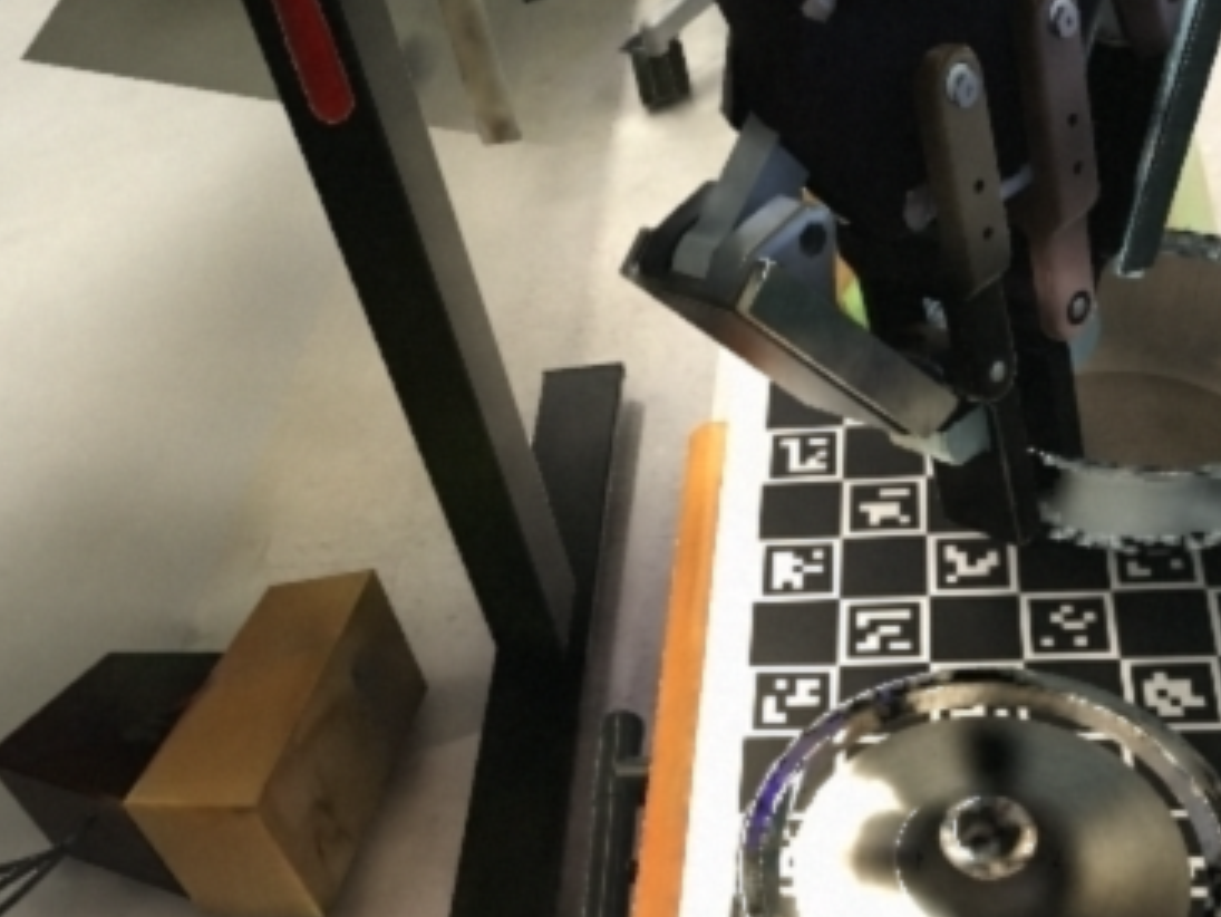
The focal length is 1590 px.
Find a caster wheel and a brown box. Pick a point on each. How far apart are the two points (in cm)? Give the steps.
Caster wheel: at (664, 71), depth ≈ 170.7 cm
Brown box: at (296, 707), depth ≈ 106.2 cm
Difference in the image plane ≈ 71.7 cm
Depth difference = 170.7 − 106.2 = 64.5 cm
Total distance = √(difference in the image plane² + depth difference²) = √(71.7² + 64.5²) = 96.4 cm
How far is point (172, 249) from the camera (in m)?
1.764
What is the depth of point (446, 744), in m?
1.196
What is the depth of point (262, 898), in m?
1.101
